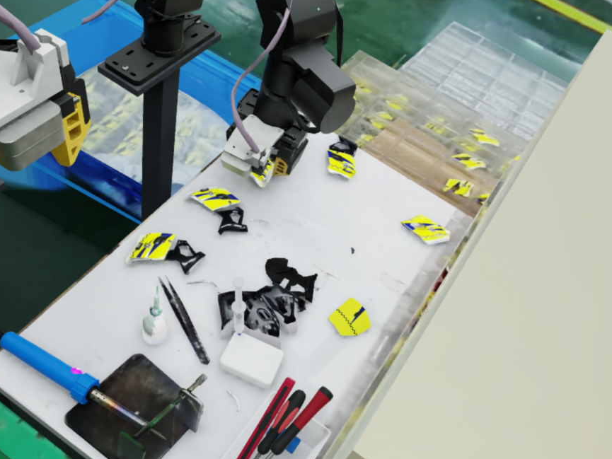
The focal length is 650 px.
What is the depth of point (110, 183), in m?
1.49
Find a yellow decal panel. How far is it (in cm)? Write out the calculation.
Pixel: (344, 320)
Endpoints: (340, 306), (361, 333)
Size in the image = √((361 - 340)² + (333 - 306)²) = 34 px
True size ≈ 4.5 cm
Depth = focal length · true size / size in the image = 650 · 4.5 / 34 = 86.0 cm
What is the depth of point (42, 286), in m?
1.60
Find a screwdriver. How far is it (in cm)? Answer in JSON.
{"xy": [295, 399], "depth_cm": 67.7}
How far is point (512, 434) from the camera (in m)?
0.42
